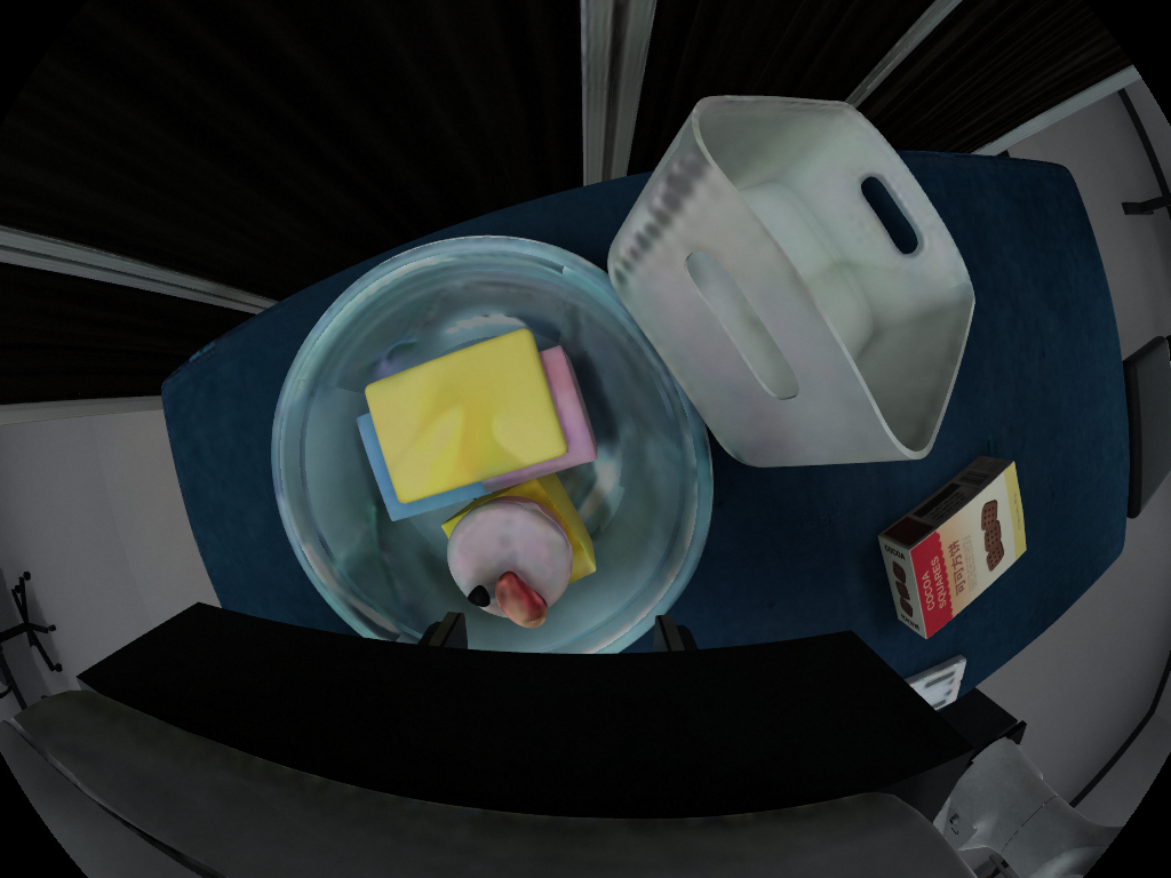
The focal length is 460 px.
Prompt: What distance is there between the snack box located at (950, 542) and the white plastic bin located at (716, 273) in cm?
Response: 29cm

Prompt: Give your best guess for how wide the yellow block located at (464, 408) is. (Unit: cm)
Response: 7cm

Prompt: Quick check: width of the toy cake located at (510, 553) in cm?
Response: 7cm

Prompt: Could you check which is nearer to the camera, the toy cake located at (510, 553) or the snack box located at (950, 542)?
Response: The toy cake

